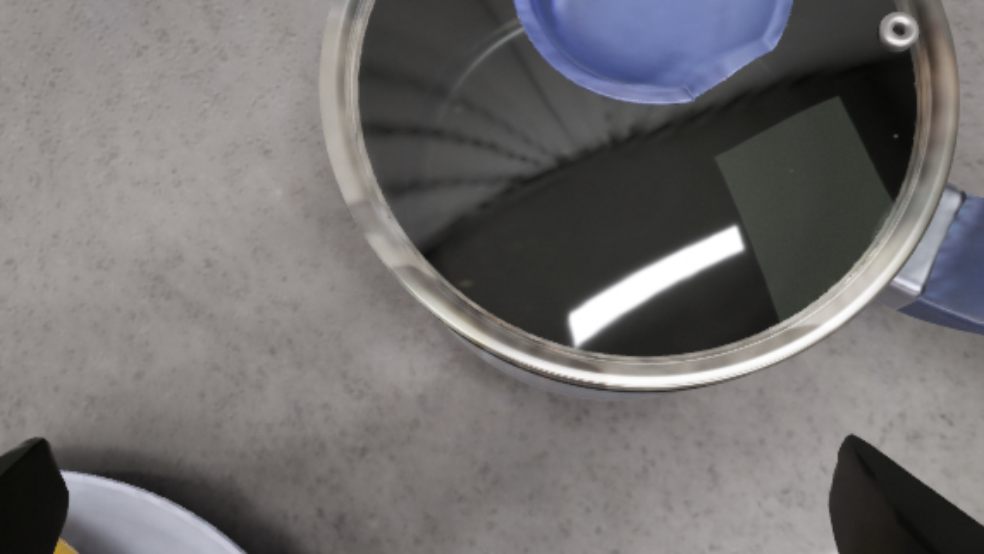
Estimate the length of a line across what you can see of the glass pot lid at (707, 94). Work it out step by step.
Actual size ~ 17.1 cm
Edge pixels: (319, 94), (959, 94)
Size in pixels = 959 - 319 = 640 px
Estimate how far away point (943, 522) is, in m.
0.077
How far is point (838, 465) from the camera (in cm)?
9.4
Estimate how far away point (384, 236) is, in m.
0.224
